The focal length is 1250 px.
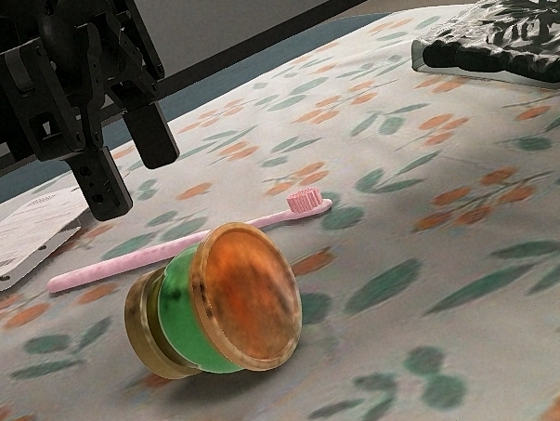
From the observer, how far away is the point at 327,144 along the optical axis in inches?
32.10

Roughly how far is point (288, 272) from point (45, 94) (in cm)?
17.5

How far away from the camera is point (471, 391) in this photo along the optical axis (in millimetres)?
426

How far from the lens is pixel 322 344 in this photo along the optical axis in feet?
1.687

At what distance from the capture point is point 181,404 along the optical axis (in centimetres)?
51.4

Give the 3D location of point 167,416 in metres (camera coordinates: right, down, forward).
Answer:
(-0.046, 0.084, 0.509)

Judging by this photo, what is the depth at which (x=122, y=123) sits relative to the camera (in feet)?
3.974

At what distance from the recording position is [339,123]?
0.856 meters

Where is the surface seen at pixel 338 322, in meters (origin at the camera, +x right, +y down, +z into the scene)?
(0.025, 0.048, 0.529)

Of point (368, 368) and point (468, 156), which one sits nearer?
point (368, 368)

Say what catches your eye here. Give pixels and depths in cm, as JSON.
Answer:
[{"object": "white flat package", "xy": [30, 228], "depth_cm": 87.2}, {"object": "pink toothbrush", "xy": [58, 282], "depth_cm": 73.7}]

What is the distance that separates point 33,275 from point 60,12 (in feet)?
0.692

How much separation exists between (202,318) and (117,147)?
63.8cm

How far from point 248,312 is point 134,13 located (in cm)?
29.0

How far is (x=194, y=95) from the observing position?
1195mm

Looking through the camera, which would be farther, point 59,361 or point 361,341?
point 59,361

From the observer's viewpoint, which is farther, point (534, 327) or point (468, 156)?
point (468, 156)

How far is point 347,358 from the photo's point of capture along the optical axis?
0.492 metres
